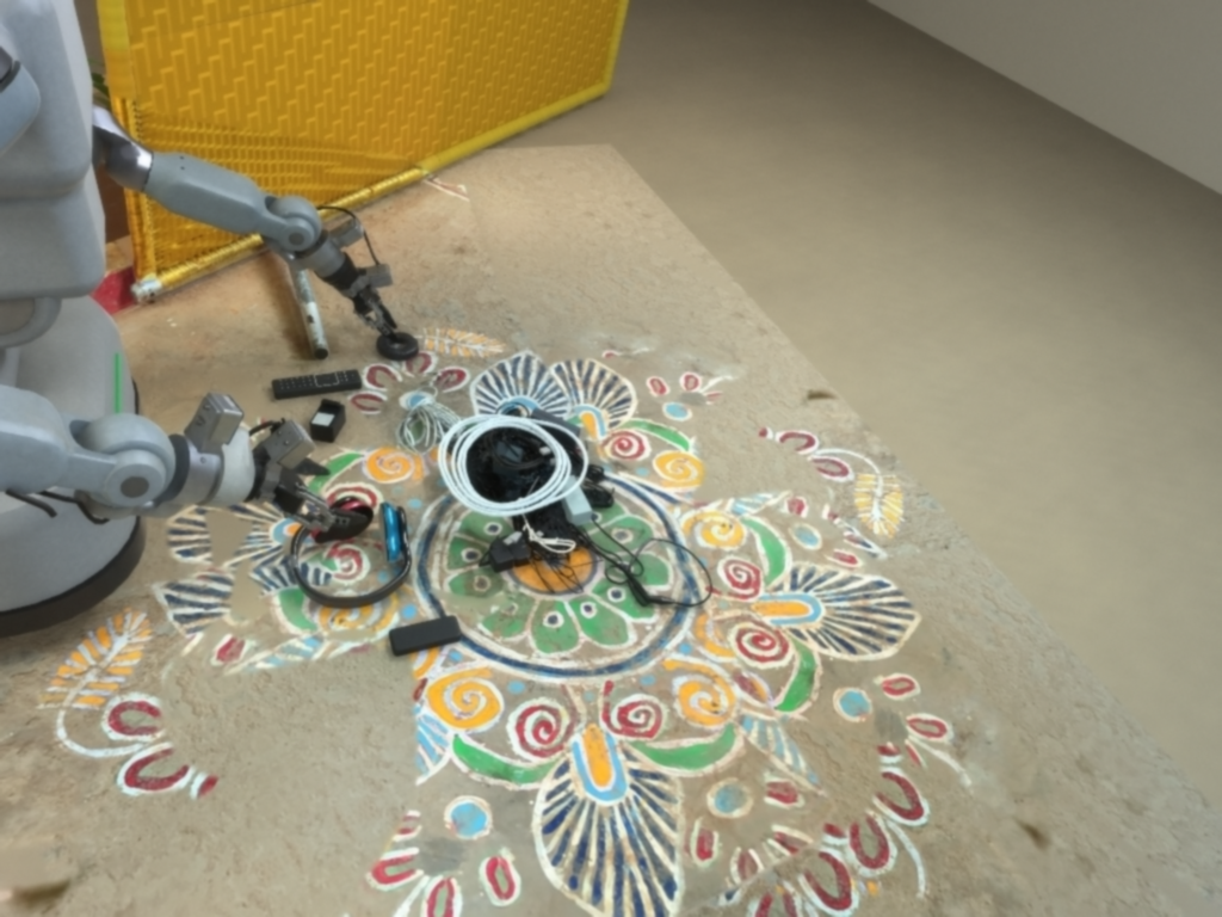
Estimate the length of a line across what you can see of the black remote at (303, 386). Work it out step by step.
True size ≈ 16.1 cm
Endpoints: (272, 390), (361, 379)
Size in pixels = sqrt((361 - 272)^2 + (390 - 379)^2) = 90 px
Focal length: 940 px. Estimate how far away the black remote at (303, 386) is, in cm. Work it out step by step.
Depth = focal length * true size / size in pixels = 940 * 16.1 / 90 = 168.2 cm
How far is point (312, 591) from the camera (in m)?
1.361
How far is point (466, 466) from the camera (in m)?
1.629
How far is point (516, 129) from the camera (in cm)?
272.9
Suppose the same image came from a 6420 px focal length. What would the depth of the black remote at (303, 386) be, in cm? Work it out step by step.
Depth = focal length * true size / size in pixels = 6420 * 16.1 / 90 = 1148.5 cm
